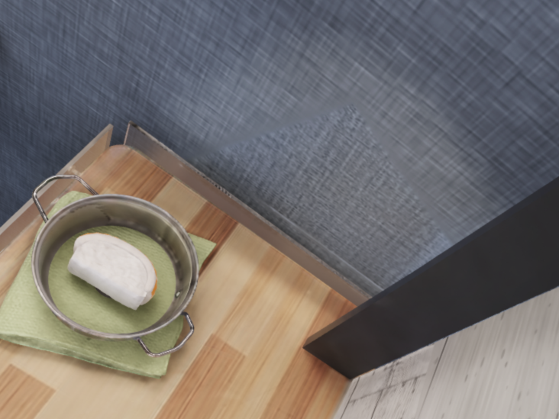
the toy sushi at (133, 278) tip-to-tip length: 5.6 centimetres
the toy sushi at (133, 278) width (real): 3.5 centimetres
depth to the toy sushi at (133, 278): 35.3 centimetres
